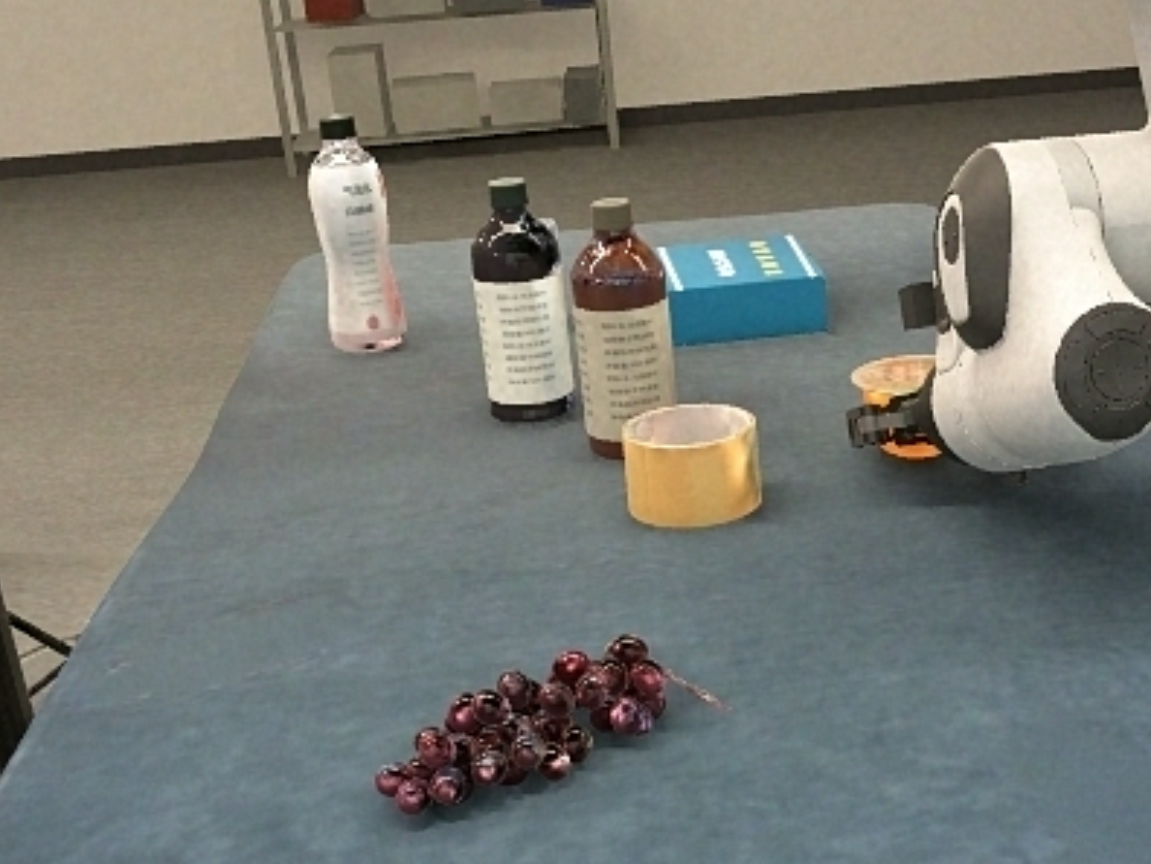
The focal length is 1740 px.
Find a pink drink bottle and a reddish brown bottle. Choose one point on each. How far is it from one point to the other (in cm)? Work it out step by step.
Pink drink bottle: at (353, 193), depth ≈ 149.1 cm
Reddish brown bottle: at (620, 306), depth ≈ 119.7 cm
Gap in the image plane ≈ 28.8 cm
Depth gap = 149.1 - 119.7 = 29.4 cm
Straight-line distance = √(gap in the image plane² + depth gap²) = √(28.8² + 29.4²) = 41.2 cm
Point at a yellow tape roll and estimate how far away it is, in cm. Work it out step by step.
Pixel: (664, 466)
Edge pixels: (625, 471), (758, 460)
Apparent span = √((758 - 625)² + (471 - 460)²) = 133 px
True span ≈ 8.7 cm
Distance from the camera = focal length × true span / apparent span = 1740 × 8.7 / 133 = 113.8 cm
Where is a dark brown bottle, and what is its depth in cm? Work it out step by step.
Pixel: (507, 295)
Edge pixels: (510, 210), (534, 421)
Apparent span = √((534 - 510)² + (421 - 210)²) = 212 px
True span ≈ 15.9 cm
Distance from the camera = focal length × true span / apparent span = 1740 × 15.9 / 212 = 130.5 cm
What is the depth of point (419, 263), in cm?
186.0
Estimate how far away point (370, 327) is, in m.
1.534
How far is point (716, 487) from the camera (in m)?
1.116
